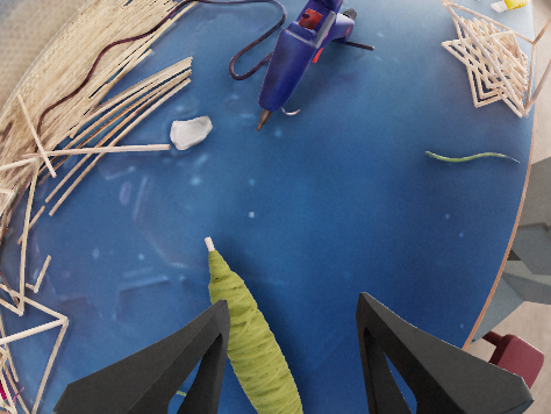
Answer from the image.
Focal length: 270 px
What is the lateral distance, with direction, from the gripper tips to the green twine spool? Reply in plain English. About 17 mm to the left, I think.
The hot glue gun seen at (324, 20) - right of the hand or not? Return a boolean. True
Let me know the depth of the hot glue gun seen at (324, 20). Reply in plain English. 154 mm, roughly.
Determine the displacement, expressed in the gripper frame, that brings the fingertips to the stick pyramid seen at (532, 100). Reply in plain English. Approximately 226 mm to the right, 110 mm up and 113 mm forward.
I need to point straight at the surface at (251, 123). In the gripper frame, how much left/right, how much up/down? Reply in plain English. The in-plane displacement from the gripper axis to the surface at (251, 123) amounts to 35 mm to the left and 62 mm up.
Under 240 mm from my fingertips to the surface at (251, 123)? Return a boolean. True
